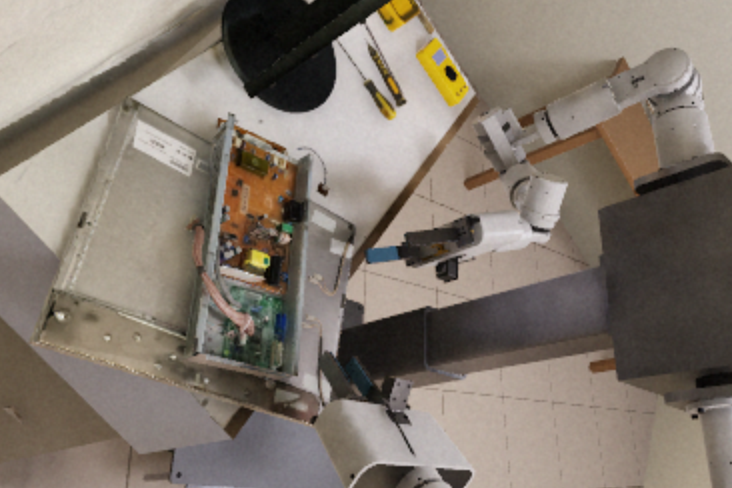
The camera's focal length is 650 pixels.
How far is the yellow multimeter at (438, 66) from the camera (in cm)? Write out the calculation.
Actual size ≈ 12.7 cm
Edges: (424, 44), (460, 99)
Apparent size = √((460 - 424)² + (99 - 44)²) = 66 px
Distance from the camera = focal length · actual size / apparent size = 650 · 12.7 / 66 = 125.1 cm
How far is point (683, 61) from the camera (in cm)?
115.1
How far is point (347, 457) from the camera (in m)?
0.608
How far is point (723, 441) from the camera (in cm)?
93.3
